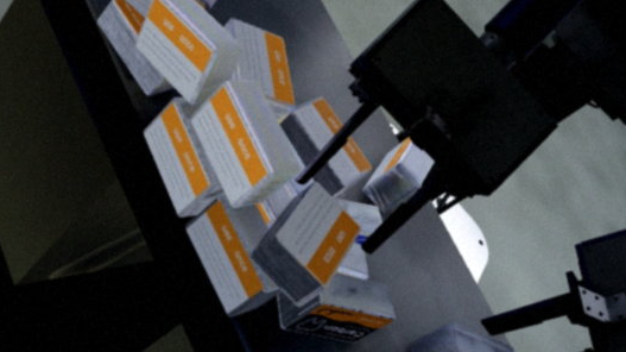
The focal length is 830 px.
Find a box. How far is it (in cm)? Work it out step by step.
Pixel: (313, 237)
Opposite edges: (279, 216), (336, 272)
Size in the image = √((336 − 279)² + (272 − 216)²) = 80 px
Actual size ≈ 6.5 cm
Distance from the camera = focal length × actual size ÷ size in the image = 830 × 6.5 ÷ 80 = 67.4 cm
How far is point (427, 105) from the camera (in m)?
0.662
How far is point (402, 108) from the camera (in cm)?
67.4
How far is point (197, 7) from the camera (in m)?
0.692
